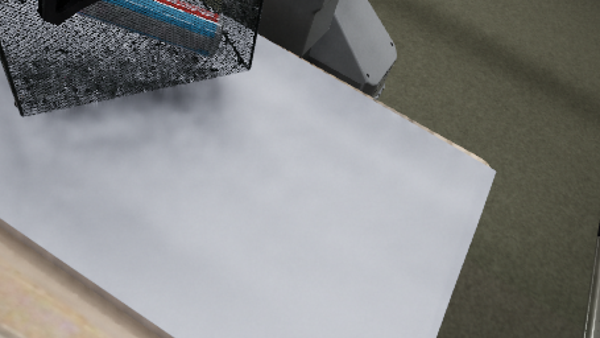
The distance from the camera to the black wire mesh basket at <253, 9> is 597 millimeters.
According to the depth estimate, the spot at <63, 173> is 567 millimeters from the camera.
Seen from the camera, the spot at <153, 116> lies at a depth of 658 millimeters.
